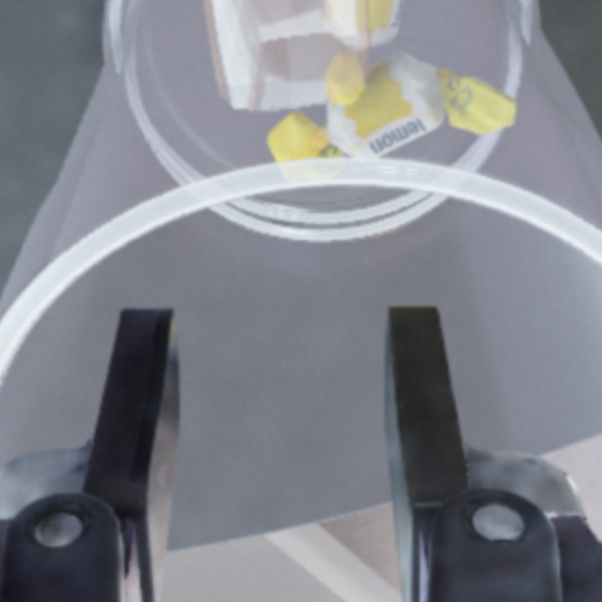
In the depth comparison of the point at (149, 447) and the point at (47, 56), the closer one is the point at (149, 447).
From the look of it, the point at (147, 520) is 12.5 cm from the camera.
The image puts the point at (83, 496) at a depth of 11.8 cm.
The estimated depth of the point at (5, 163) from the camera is 28.0 cm.
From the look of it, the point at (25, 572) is 11.0 cm from the camera.
